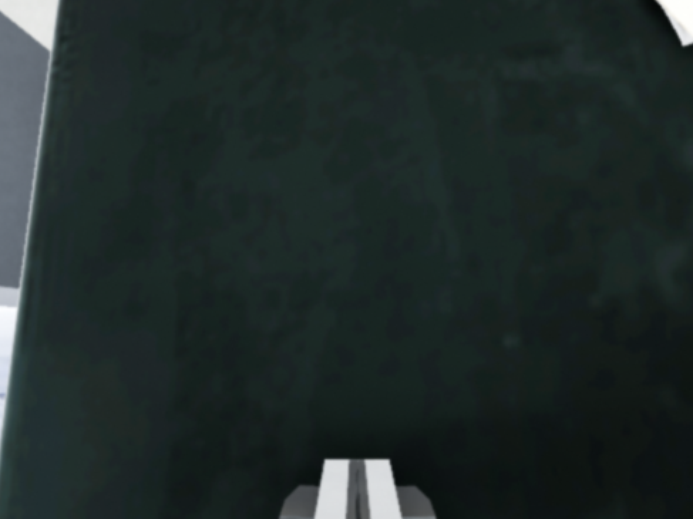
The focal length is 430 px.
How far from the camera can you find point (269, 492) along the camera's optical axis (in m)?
0.109

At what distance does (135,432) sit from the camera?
0.116 m

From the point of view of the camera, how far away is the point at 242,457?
11.1 centimetres

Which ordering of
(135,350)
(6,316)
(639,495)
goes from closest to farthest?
(639,495) < (135,350) < (6,316)

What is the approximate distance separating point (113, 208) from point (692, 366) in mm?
158

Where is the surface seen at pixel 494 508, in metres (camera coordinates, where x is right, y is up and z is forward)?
(0.034, -0.057, 0.102)

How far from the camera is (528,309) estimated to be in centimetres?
10.8

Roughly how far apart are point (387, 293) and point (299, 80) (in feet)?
0.226

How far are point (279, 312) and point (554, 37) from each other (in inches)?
4.30

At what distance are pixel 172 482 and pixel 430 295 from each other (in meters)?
0.081

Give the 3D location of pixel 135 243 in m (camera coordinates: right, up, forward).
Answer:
(-0.060, 0.005, 0.125)

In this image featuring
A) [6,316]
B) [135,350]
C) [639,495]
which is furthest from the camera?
[6,316]

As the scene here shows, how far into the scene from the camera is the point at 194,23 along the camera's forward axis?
0.445 feet

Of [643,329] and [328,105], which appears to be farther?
[328,105]

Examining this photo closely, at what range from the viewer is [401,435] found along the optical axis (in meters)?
0.107

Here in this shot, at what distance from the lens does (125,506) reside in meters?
0.113

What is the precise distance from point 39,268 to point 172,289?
0.042 m

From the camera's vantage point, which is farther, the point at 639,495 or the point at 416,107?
the point at 416,107

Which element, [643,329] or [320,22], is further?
[320,22]

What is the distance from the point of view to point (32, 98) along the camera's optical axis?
24.1 cm

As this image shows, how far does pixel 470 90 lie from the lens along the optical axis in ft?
0.394

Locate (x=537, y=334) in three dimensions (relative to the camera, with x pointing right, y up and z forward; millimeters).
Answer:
(47, -18, 107)

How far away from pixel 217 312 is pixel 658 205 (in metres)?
0.118
